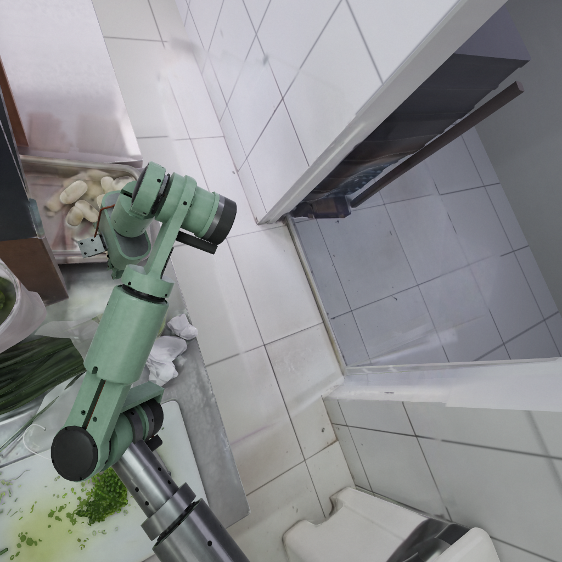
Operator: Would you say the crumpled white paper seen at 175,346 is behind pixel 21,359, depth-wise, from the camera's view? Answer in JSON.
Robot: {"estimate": true}
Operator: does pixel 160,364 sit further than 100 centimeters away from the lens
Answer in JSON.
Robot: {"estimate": false}
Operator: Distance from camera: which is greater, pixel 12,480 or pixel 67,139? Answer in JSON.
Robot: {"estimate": "pixel 67,139"}
